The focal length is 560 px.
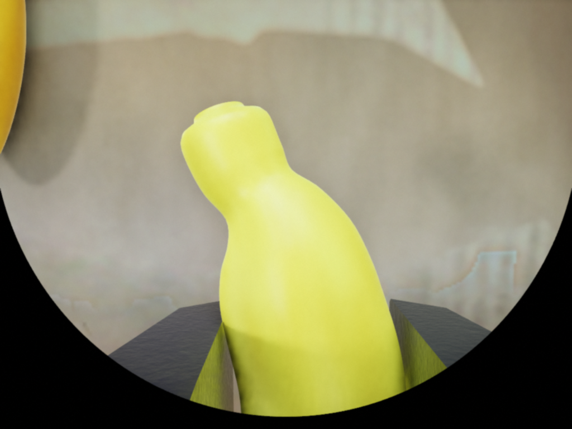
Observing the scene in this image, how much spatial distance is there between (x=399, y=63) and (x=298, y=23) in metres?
0.024

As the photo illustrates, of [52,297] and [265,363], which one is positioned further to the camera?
[52,297]

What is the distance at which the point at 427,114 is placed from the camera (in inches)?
4.93

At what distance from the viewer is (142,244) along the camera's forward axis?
130 millimetres

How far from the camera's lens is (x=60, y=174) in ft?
0.420

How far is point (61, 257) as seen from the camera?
131 millimetres

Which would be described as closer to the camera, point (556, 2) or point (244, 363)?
point (244, 363)

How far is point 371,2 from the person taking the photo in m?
0.122

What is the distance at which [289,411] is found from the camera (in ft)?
0.209

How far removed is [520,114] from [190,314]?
0.298ft

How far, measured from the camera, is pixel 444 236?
0.129 metres

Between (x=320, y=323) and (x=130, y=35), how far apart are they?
8.9 centimetres

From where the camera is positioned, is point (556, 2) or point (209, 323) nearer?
point (209, 323)

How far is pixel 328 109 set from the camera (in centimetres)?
12.5

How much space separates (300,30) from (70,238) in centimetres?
7.1

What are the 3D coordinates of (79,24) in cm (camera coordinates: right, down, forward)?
(-4.6, -4.2, 12.3)

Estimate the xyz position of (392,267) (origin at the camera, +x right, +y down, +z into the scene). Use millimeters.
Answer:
(25, 12, 130)
